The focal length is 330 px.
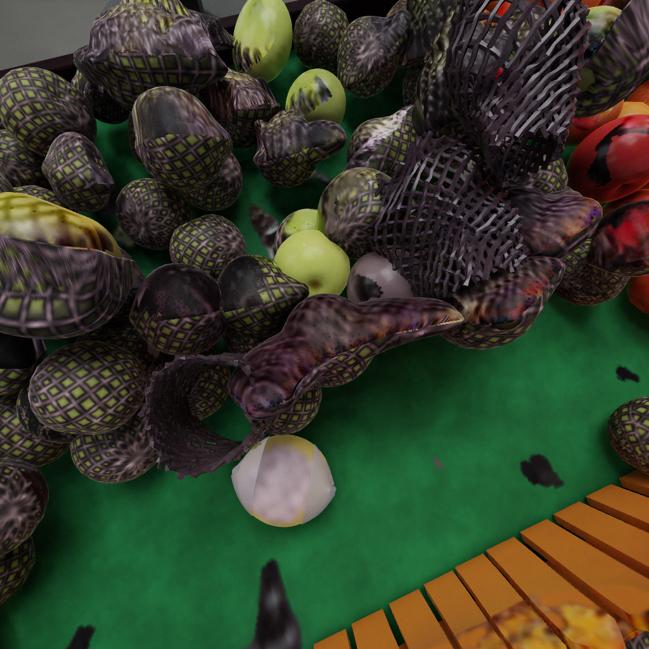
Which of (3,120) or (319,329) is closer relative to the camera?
(319,329)

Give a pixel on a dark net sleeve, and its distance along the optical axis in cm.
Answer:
(483, 116), 20.2 cm

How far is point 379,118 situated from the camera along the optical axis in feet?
1.192

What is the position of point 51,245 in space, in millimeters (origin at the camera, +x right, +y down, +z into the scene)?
(-138, -40, 167)

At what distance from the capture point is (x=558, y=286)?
358mm

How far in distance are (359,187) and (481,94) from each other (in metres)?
0.099

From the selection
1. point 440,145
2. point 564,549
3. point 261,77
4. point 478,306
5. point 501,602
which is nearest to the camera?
point 478,306

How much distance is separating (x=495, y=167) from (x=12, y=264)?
0.289 m

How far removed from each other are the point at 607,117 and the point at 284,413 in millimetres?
449

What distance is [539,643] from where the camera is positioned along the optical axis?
0.222 metres

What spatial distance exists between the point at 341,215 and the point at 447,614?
33.9cm

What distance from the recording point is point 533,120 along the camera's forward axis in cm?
19.0

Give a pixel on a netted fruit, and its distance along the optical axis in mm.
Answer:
(199, 149), 262 mm

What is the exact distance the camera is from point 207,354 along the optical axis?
300 mm

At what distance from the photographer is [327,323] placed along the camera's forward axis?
227 millimetres

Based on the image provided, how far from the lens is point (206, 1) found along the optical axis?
0.950 m

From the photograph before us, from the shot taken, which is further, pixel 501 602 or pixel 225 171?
pixel 225 171

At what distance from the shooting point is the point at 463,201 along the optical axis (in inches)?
8.52

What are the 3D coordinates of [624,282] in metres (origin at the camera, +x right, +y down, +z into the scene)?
(0.308, -0.043, 0.339)
